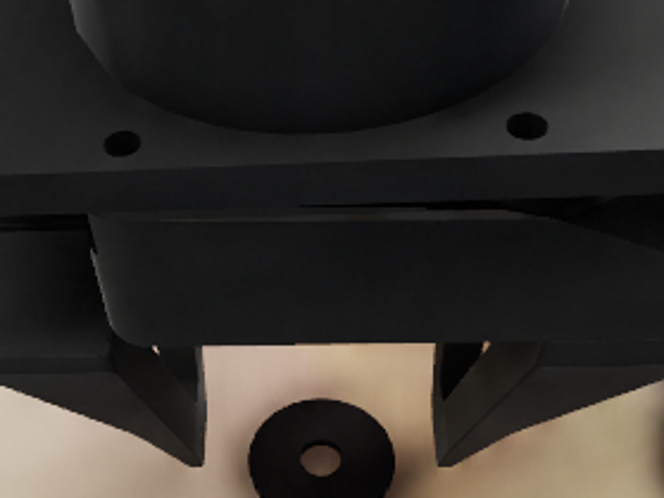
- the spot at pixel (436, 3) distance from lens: 9.5 centimetres
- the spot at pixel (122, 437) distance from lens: 20.8 centimetres
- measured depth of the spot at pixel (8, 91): 10.9 centimetres
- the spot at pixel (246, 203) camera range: 10.4 centimetres
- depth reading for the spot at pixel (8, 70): 11.1 centimetres
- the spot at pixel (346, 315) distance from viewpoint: 11.8 centimetres
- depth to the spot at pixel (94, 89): 10.9 centimetres
